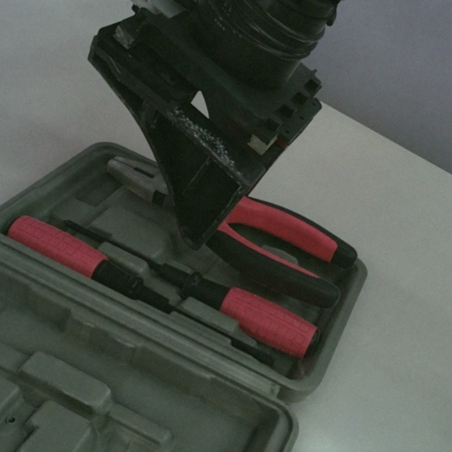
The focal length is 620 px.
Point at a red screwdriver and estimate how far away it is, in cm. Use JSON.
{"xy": [265, 328], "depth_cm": 33.4}
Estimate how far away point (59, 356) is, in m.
0.301
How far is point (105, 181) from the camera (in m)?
0.416
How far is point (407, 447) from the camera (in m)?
0.328
